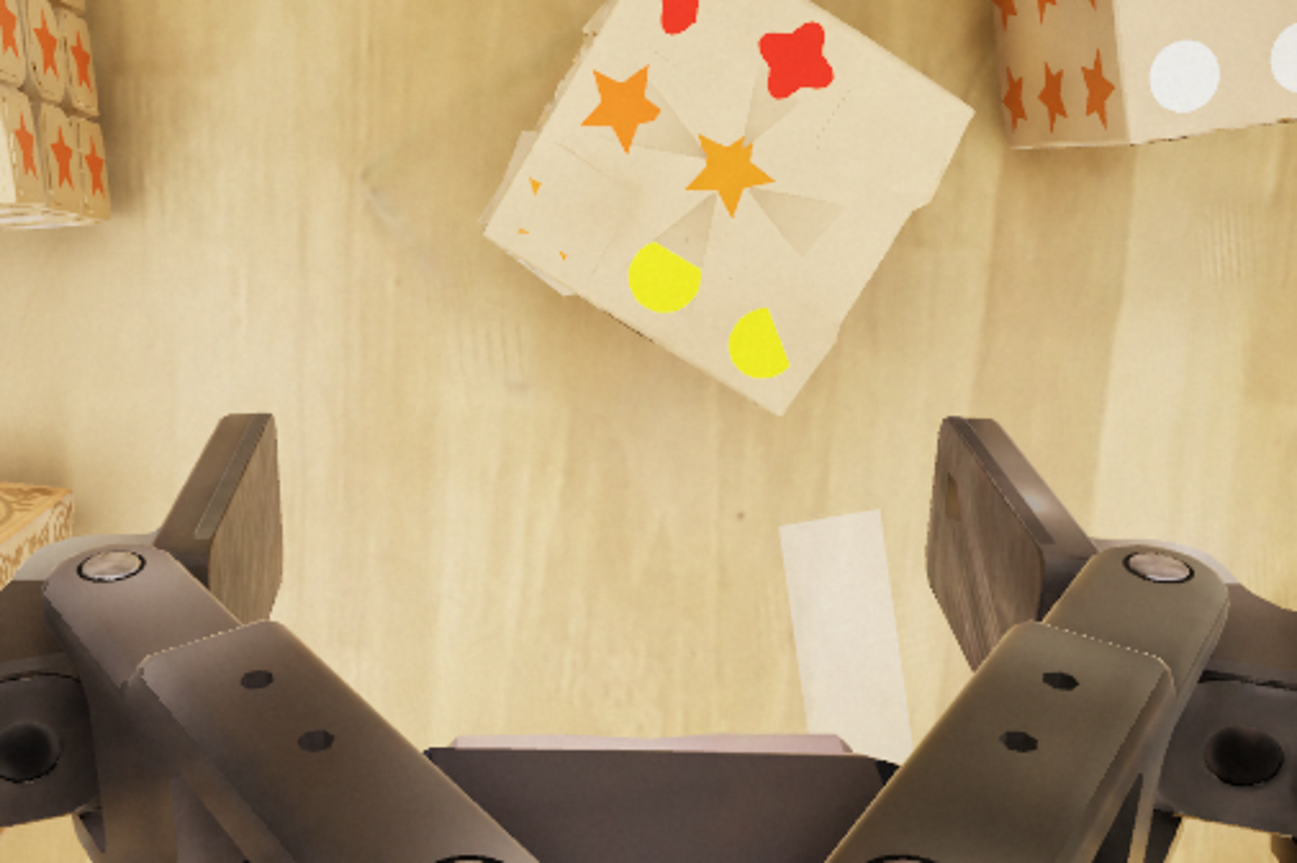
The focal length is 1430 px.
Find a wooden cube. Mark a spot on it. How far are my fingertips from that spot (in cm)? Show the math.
Where the fingertips would meet: pixel (605, 464), depth ~ 18.0 cm
Wooden cube: pixel (753, 258), depth ~ 22.1 cm
Forward = object depth - fingertip depth = 22.1 - 18.0 = 4.1 cm
Right of the fingertips ~ 2.5 cm
Down from the fingertips ~ -3.0 cm
Distance = sqrt(forward**2 + right**2 + down**2) = sqrt(4.1**2 + 2.5**2 + (-3.0)**2) = 5.7 cm
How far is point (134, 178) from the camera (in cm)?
27.2
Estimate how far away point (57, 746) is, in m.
0.12
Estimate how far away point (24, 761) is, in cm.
12.2
